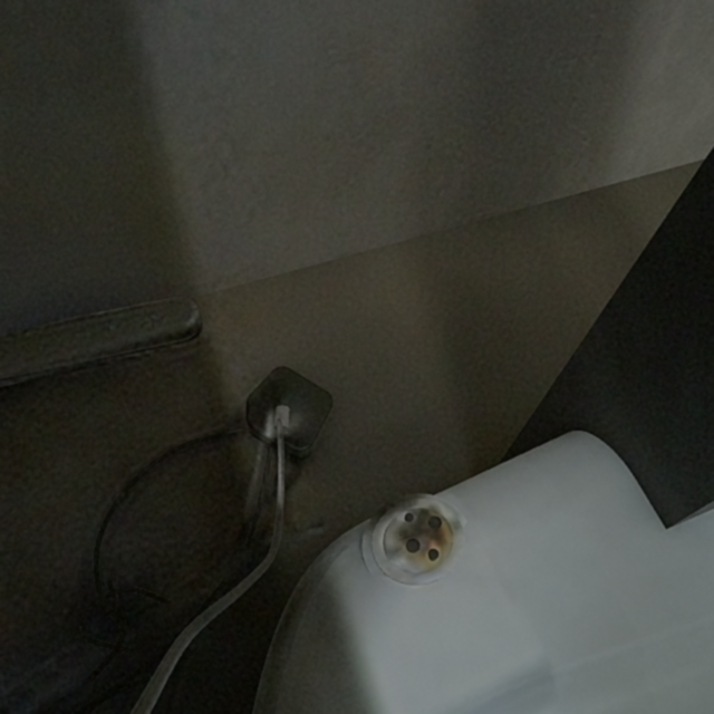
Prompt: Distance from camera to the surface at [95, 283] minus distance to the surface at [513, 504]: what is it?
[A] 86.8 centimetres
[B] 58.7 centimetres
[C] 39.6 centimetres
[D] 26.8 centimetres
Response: [C] 39.6 centimetres

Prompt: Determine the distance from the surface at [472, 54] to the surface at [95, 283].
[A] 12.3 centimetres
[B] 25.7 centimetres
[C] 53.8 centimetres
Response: [C] 53.8 centimetres

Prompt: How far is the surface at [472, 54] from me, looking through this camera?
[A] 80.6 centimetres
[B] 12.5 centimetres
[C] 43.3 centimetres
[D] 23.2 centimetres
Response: [A] 80.6 centimetres

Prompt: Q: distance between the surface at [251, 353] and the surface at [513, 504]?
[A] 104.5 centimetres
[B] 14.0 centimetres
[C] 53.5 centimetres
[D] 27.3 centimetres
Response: [C] 53.5 centimetres

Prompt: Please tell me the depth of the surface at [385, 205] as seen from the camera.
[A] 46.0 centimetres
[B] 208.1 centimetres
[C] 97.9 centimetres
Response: [C] 97.9 centimetres

